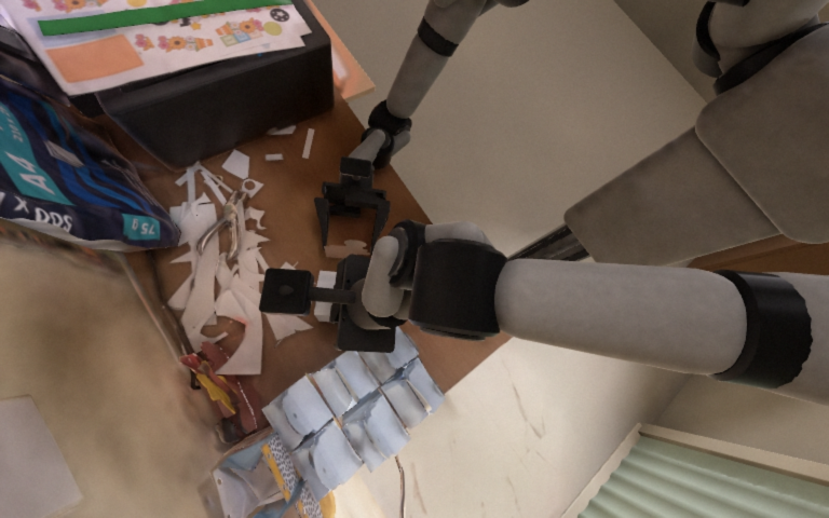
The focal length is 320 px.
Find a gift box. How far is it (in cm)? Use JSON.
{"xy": [304, 417], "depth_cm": 37.8}
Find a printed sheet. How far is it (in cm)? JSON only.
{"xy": [202, 36], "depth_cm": 43.7}
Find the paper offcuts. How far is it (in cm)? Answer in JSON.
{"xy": [244, 267], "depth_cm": 51.2}
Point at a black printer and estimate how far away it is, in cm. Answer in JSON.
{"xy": [226, 101], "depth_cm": 47.3}
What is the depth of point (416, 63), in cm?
48.1
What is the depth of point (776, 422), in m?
1.199
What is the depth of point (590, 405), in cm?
151.8
